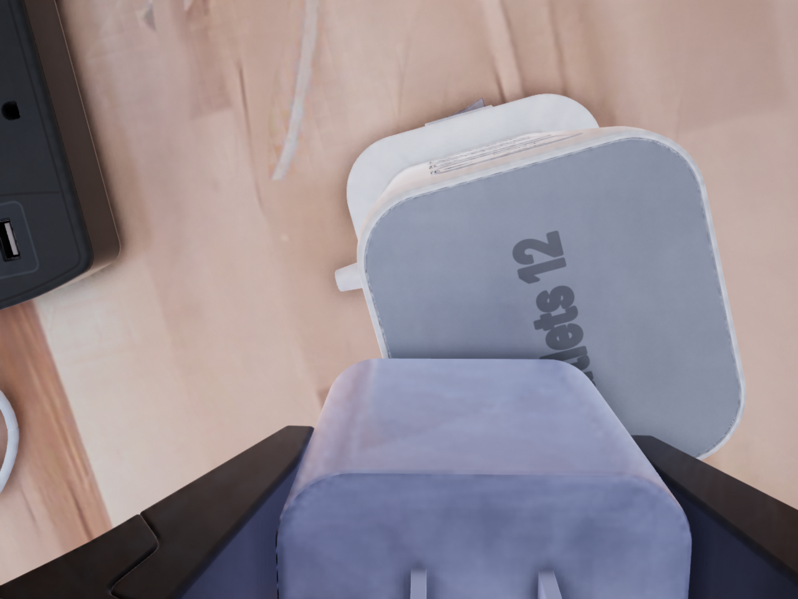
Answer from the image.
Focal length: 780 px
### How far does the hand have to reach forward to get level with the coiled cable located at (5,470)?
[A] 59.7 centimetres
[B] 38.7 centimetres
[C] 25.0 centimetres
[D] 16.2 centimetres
[D]

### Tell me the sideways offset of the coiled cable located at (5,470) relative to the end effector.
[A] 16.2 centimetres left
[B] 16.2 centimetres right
[A]

